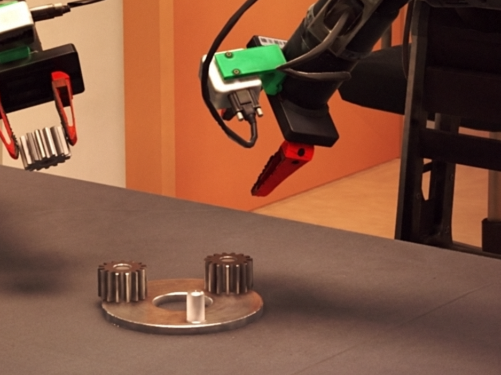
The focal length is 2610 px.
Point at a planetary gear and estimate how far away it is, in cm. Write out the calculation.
Location: (234, 274)
Endpoints: (204, 273), (252, 273)
Apparent size = 252 - 204 = 48 px
True size ≈ 4.2 cm
Distance = focal length × true size / apparent size = 2610 × 4.2 / 48 = 228.4 cm
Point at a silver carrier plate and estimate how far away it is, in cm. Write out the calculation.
Location: (201, 321)
Endpoints: (102, 306), (262, 306)
Apparent size = 262 - 102 = 160 px
True size ≈ 13.6 cm
Distance = focal length × true size / apparent size = 2610 × 13.6 / 160 = 221.8 cm
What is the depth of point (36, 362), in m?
2.098
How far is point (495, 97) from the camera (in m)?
2.686
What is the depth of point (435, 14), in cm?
271.9
